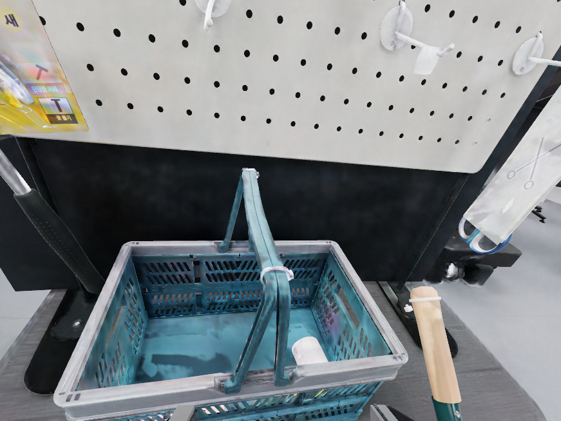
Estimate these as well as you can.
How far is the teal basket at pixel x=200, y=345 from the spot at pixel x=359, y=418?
The distance separating the teal basket at pixel x=200, y=345 and the spot at pixel x=359, y=418 is roughly 24.2cm.
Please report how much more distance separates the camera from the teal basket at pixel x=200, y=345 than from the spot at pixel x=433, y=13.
The range offset of the teal basket at pixel x=200, y=345 beyond the spot at pixel x=433, y=13 is 5.5cm.
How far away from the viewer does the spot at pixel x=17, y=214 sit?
Along the camera's viewing axis, the spot at pixel x=17, y=214 is 33.7cm out.
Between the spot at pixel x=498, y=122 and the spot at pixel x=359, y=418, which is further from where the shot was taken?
As for the spot at pixel x=359, y=418 and the spot at pixel x=498, y=122, the farther away is the spot at pixel x=498, y=122.
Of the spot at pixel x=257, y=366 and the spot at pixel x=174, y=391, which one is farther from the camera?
Looking at the spot at pixel x=174, y=391 and the spot at pixel x=257, y=366, the one further back is the spot at pixel x=257, y=366.
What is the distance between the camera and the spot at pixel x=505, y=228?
The spot at pixel x=505, y=228 has a depth from the camera of 32.4cm.
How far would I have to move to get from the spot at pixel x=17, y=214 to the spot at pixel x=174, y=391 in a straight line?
The Euclidean distance from the spot at pixel x=17, y=214 to the spot at pixel x=174, y=391 measures 35.1cm.
